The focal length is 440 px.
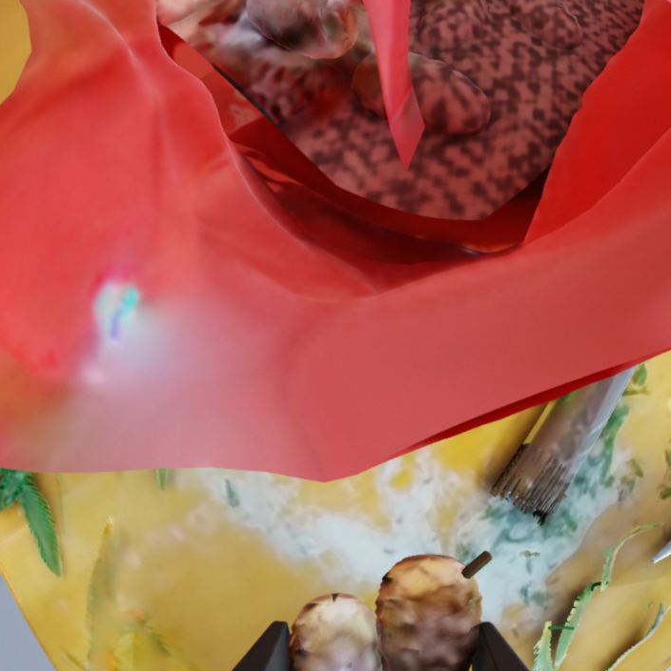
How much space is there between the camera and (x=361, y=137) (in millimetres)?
111

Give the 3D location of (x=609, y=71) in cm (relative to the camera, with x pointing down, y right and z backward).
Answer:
(-6.3, 6.0, -7.4)

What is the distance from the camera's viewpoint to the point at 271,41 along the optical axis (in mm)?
123

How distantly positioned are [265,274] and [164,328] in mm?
33

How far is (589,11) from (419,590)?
0.200 metres

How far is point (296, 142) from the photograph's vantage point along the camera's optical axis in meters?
0.113

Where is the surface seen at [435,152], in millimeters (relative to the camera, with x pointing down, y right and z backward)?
(-49, 25, -108)

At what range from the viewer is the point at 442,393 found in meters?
0.020

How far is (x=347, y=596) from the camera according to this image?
0.089 metres

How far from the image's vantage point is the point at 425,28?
113 millimetres

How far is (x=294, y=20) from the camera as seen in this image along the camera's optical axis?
90 millimetres

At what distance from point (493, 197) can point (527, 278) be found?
0.085 meters

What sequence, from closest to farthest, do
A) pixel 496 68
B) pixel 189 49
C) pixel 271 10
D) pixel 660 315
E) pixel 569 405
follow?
pixel 660 315, pixel 271 10, pixel 496 68, pixel 569 405, pixel 189 49

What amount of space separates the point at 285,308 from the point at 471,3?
0.130 m

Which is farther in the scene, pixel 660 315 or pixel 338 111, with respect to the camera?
pixel 338 111

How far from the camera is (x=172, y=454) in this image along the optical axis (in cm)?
2.0
